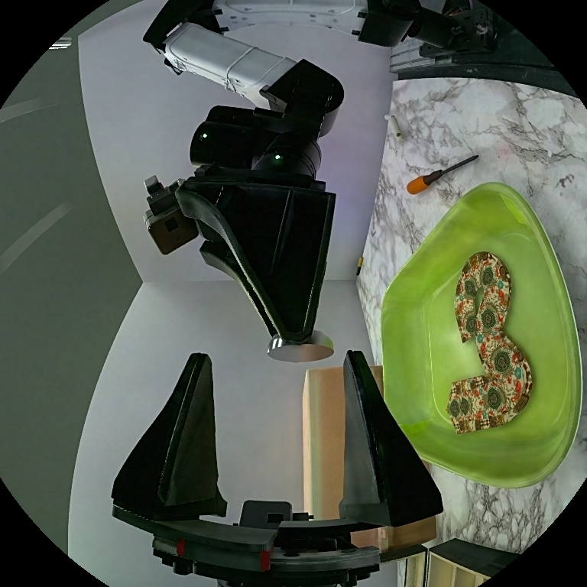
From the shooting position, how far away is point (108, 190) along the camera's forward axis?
24.09 inches

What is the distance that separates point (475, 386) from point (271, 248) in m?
0.307

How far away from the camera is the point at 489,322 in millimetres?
220

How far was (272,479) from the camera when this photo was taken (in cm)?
44.5

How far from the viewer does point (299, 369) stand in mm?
661

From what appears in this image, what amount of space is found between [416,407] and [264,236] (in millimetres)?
397

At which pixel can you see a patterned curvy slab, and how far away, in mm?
[501,382], 185 mm

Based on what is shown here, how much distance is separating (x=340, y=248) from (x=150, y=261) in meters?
0.750

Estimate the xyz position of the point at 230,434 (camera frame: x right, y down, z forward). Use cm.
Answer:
(-16.2, 36.1, 52.4)

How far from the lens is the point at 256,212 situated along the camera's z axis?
0.143 metres

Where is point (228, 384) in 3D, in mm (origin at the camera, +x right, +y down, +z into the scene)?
(-185, 256, 626)

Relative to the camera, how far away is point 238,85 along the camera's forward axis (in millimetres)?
184

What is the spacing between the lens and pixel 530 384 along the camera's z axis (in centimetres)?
14.2

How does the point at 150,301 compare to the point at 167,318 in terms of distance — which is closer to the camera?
the point at 167,318

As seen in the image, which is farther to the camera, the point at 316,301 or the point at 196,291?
the point at 196,291

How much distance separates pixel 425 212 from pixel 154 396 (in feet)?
2.714

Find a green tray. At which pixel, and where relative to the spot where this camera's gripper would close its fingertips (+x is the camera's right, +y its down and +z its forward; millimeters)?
(436,361), offset (252, 77, 231)

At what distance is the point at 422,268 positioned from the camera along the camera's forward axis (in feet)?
1.069

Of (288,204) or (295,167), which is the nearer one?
(288,204)
